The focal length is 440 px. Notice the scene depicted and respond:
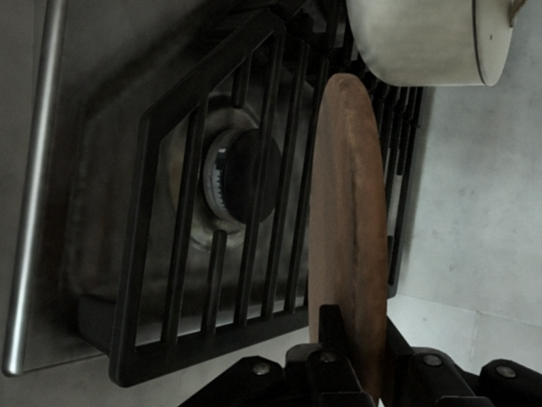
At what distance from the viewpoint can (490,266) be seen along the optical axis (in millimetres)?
608

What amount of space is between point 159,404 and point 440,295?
0.459 metres

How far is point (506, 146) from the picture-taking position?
611 mm

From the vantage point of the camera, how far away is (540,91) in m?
0.593

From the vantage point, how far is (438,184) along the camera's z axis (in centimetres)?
65.8

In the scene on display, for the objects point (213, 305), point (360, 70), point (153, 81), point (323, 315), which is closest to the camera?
point (323, 315)

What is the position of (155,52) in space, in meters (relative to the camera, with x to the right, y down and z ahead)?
(-0.077, -0.101, 0.302)

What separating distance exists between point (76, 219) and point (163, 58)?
0.129 m

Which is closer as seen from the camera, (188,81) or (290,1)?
(188,81)

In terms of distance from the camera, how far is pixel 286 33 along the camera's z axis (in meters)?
0.340

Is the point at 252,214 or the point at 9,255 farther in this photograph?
the point at 252,214

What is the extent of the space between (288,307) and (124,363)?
0.561 feet

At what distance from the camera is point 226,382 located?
10.7 centimetres

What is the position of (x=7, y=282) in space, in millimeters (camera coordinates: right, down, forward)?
(-136, 41, 230)

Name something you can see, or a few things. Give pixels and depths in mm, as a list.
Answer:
- brown wooden disc [360, 210]: 136 mm
- black stove grate [128, 369]: 236 mm

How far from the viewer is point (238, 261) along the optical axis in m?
0.419

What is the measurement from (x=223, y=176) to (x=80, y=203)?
0.343 feet

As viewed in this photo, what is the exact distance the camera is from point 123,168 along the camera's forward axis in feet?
0.989
